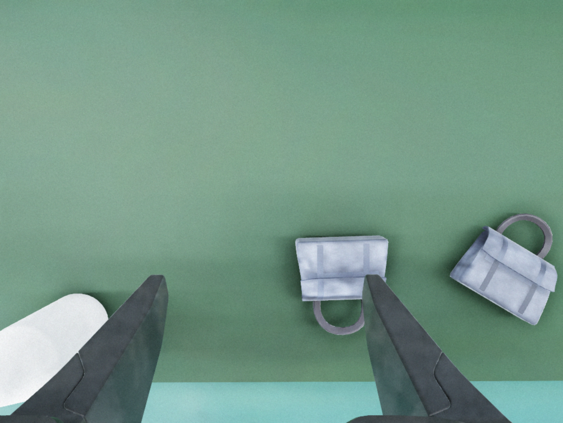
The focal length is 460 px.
camera-to-purse located at (485, 269) distance (cm) ... 23.0
point (39, 375) z distance from camera (cm) ... 17.9
point (61, 380) or point (112, 187) farther away ... point (112, 187)
camera depth of point (506, 200) (cm) ... 24.6
the purse located at (485, 269) ↔ point (474, 185) distance (cm) ... 4.5
